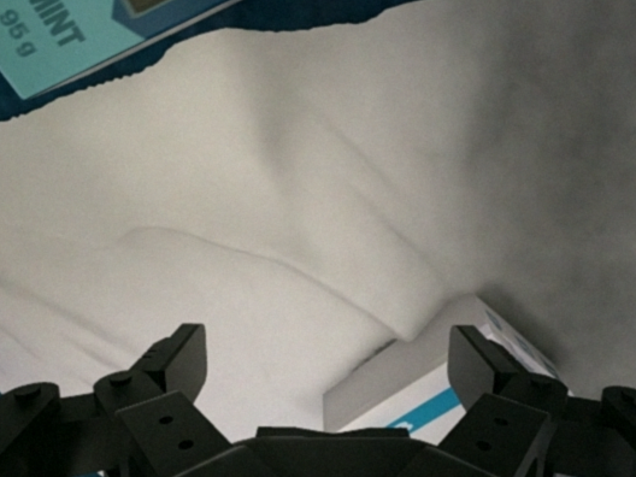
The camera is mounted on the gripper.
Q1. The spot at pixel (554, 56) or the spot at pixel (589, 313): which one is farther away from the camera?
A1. The spot at pixel (589, 313).

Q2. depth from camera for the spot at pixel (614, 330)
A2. 10.5in.

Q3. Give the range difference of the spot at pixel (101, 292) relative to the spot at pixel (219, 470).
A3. 7.7in.

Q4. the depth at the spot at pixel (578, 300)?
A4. 10.0in.

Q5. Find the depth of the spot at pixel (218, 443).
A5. 2.7in.

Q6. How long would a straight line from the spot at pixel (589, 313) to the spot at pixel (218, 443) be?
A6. 10.6in.

